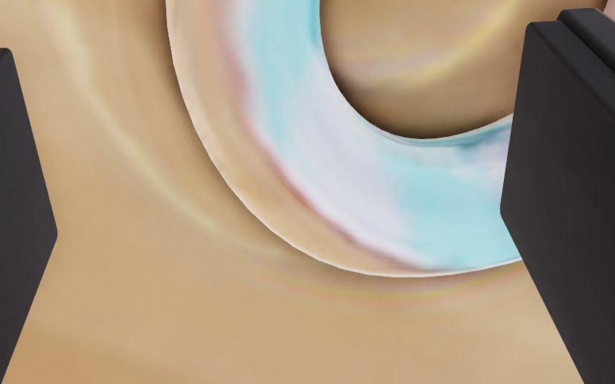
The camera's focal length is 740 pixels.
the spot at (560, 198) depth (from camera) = 6.5 centimeters
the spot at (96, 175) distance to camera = 12.9 centimeters
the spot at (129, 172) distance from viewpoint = 12.9 centimeters
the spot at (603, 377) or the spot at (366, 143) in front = The spot at (603, 377)
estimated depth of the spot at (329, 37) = 12.3 centimeters
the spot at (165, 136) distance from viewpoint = 12.7 centimeters
